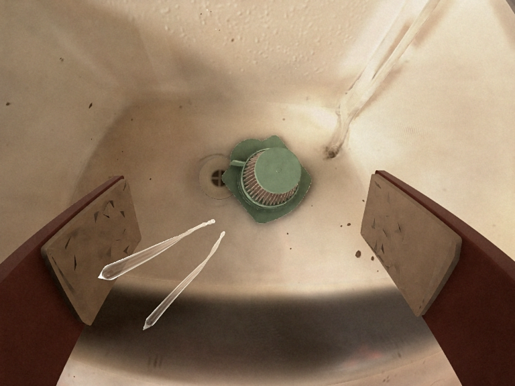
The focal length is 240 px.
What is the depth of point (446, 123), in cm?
13.8
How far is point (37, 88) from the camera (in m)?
0.144
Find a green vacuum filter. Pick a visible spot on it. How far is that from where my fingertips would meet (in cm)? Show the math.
Where the fingertips would meet: at (250, 208), depth ≈ 7.1 cm
Green vacuum filter: at (267, 183), depth ≈ 19.9 cm
Ahead = object depth - fingertip depth = 19.9 - 7.1 = 12.8 cm
Right of the fingertips ≈ 1.0 cm
Down from the fingertips ≈ -1.2 cm
Distance = sqrt(ahead^2 + right^2 + down^2) = sqrt(12.8^2 + 1.0^2 + (-1.2)^2) = 12.9 cm
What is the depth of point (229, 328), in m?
0.191
